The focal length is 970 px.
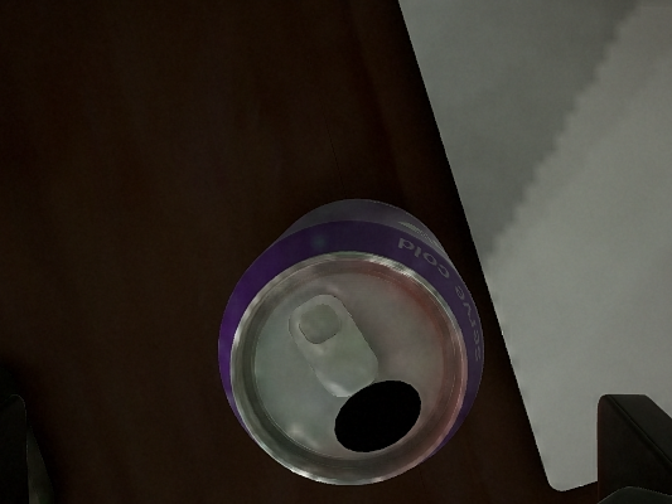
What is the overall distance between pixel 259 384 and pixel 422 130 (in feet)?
0.46

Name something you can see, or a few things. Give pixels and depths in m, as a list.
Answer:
- purple soda can [303, 348]: 0.224 m

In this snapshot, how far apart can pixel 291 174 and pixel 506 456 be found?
0.417ft

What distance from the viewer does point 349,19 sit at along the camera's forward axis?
0.33 m

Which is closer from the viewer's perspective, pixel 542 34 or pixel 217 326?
pixel 542 34

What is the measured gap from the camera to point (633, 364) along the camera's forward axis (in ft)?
1.10

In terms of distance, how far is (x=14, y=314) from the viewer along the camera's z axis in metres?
0.35

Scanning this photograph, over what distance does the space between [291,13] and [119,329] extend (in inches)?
5.01

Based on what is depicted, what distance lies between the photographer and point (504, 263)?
1.093 ft

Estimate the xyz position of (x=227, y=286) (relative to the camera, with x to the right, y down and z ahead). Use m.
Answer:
(-0.038, 0.012, 0.346)

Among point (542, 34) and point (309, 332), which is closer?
point (309, 332)

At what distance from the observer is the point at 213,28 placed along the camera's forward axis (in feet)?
1.10

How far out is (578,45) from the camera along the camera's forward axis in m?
0.32

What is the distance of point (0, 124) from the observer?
34.3 cm

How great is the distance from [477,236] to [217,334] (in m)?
0.10

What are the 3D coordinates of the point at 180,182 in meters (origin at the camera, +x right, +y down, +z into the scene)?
(-0.054, -0.025, 0.343)

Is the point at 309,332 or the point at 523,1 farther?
the point at 523,1

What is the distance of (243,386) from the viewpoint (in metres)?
0.23
